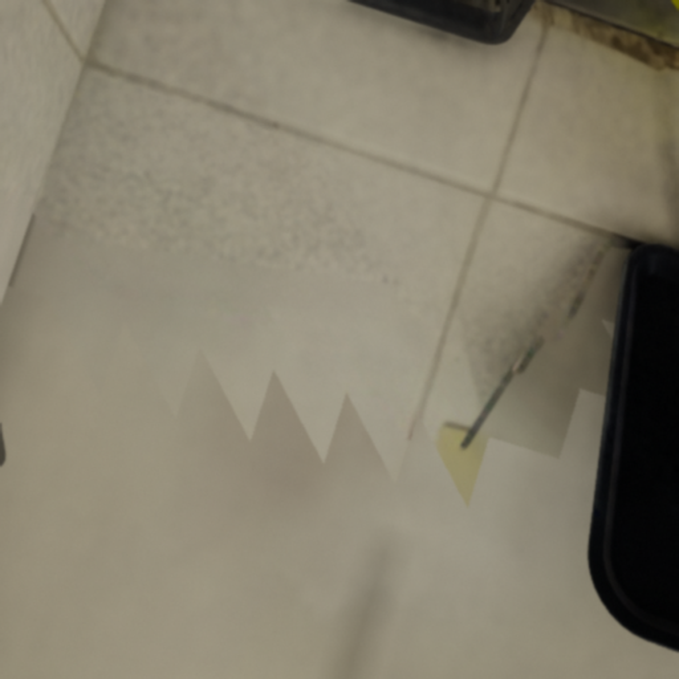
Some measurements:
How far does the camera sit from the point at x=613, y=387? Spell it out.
Five hundred eighty-eight millimetres.

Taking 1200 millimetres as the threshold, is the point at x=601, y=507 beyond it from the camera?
Nope.

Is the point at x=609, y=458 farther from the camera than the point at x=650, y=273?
Nope.

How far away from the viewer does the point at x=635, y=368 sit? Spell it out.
Six hundred twenty-four millimetres.

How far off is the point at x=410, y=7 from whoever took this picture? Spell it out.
Six hundred fifty-five millimetres.

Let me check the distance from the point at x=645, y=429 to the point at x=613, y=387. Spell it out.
Forty-five millimetres.

